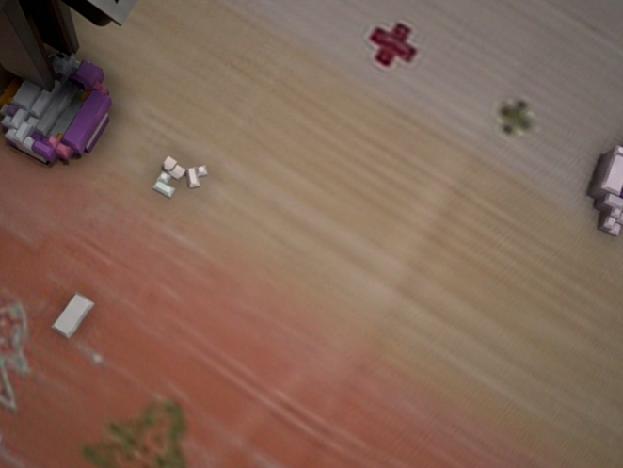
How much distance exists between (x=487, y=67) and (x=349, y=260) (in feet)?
0.345

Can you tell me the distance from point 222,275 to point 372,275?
60 mm

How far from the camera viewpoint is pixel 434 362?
0.355 meters

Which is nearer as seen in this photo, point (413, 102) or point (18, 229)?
point (18, 229)

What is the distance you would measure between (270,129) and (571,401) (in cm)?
16.2

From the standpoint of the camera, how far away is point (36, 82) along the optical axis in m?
0.340

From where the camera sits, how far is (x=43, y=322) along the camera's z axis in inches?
13.43

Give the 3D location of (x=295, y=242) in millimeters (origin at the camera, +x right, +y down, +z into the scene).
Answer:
(-6, 3, 360)

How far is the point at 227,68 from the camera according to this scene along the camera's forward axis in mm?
374

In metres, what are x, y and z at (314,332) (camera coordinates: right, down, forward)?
(0.001, 0.039, 0.352)

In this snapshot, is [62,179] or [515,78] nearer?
[62,179]

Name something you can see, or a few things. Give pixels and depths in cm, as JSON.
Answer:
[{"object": "long white brick", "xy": [70, 314], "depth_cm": 33.8}]

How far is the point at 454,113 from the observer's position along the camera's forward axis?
381 millimetres

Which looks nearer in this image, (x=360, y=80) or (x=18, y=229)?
(x=18, y=229)

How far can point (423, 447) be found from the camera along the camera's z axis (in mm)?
347

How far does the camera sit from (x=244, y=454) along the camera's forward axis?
1.110 feet

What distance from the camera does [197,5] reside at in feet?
1.244

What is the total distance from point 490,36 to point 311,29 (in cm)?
7.8
